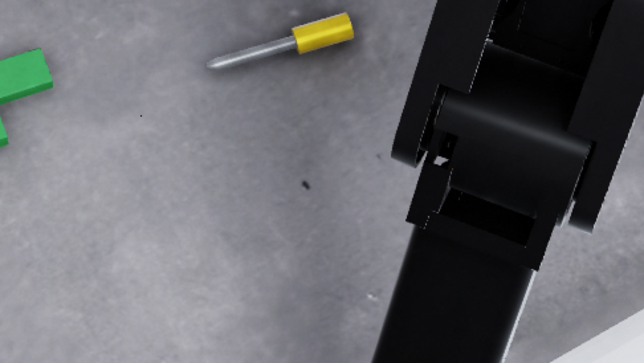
the holder at pixel (19, 73) to the pin at pixel (331, 32) dist (metres): 0.17
extra camera distance the pin at pixel (331, 32) compared to the spot at (643, 66) (metres): 0.44
the spot at (384, 20) to the spot at (86, 16) dist (metres): 0.17
the spot at (62, 335) to the spot at (643, 66) dist (metres): 0.47
depth at the holder at pixel (19, 73) (metres): 1.32
distance from the spot at (643, 331) to the spot at (223, 202) (metres): 0.24
camera range to the spot at (223, 202) (metres): 1.30
